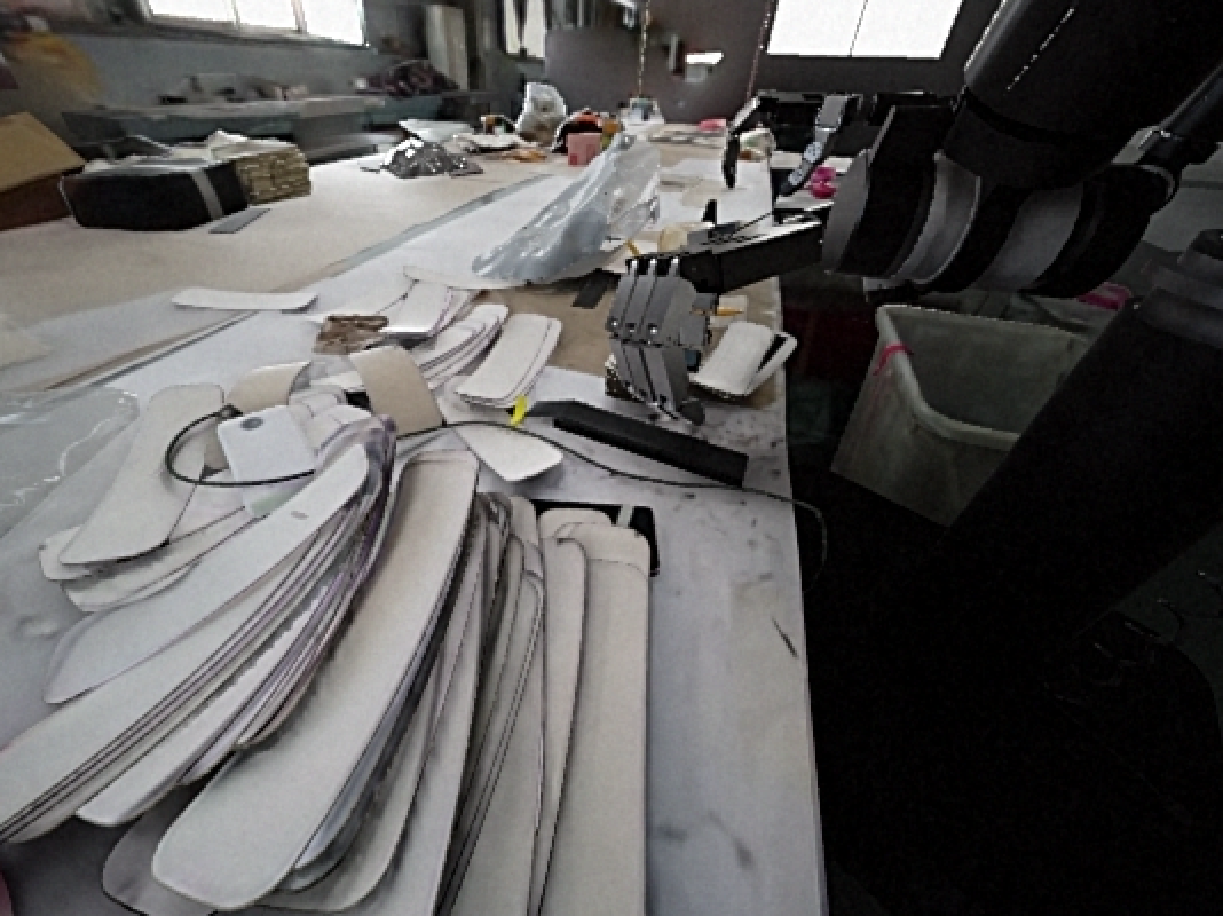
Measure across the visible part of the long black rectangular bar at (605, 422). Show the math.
Actual span ≈ 22.4 cm
Opposite edges: (534, 403), (705, 449)
Span in the image = √((705 - 534)² + (449 - 403)²) = 177 px
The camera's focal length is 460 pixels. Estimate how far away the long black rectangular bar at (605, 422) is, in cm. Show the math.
Depth = focal length · actual span / span in the image = 460 · 22.4 / 177 = 58.2 cm
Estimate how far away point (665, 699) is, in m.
0.332
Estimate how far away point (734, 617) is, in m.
0.385
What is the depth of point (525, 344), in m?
0.731
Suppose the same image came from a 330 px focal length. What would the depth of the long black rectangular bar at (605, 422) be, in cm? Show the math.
Depth = focal length · actual span / span in the image = 330 · 22.4 / 177 = 41.8 cm
